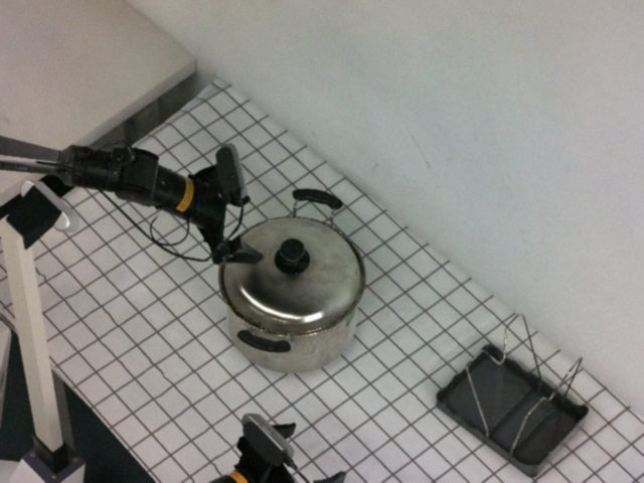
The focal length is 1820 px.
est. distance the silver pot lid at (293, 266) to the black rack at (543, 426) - 0.45m.
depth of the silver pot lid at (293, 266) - 2.72m.
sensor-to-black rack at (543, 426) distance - 2.76m.
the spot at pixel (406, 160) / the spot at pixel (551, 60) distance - 0.48m.
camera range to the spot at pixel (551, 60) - 2.43m.
